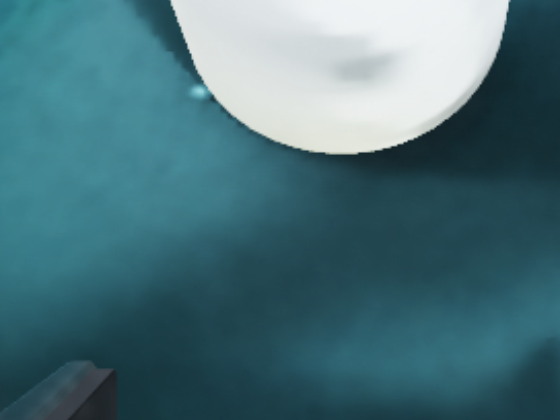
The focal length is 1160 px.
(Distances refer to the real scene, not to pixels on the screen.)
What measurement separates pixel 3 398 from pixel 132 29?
90 mm

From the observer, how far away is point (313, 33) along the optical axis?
205 mm

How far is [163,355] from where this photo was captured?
255mm

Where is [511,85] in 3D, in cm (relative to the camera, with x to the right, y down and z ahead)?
(5.4, -2.9, 26.9)

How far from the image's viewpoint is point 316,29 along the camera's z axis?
20.3cm

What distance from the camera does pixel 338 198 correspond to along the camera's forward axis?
263mm

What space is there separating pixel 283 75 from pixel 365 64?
17mm

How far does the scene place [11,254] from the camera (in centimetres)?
26.4

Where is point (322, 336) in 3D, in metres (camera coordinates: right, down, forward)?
(0.009, 0.028, 0.254)

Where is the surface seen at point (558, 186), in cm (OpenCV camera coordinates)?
(6.3, -0.5, 26.1)

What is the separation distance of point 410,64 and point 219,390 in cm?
8.3

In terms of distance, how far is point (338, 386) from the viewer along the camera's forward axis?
0.822ft

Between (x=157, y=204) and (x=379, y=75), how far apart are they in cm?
6.8

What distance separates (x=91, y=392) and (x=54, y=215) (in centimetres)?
12.0

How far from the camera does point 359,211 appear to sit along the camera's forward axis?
0.859 feet

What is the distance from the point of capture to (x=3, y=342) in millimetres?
258

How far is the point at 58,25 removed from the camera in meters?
0.280
